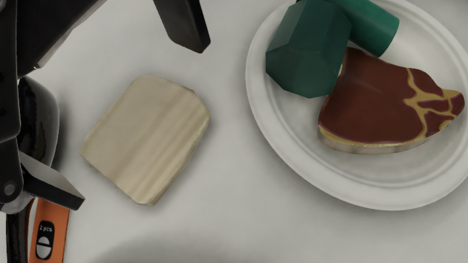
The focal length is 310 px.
What distance is the toy bread slice at x=155, y=111 from the camera at?
Options: 318 mm | 178 mm
178 mm
The toy bread slice at x=155, y=111 from the brown toy food at x=402, y=95, distance?
Options: 73 mm | 141 mm | 37 mm | 273 mm
141 mm
Tell me if the toy bread slice at x=155, y=111 is wider than 30 mm.
Options: No | Yes
Yes
What depth would a depth sensor at the camera report for the green toy block at x=301, y=64?
Options: 224 mm | 144 mm
144 mm
Give me the range from the camera to the brown toy food at x=402, y=95.
Options: 145 mm | 34 mm | 70 mm
145 mm
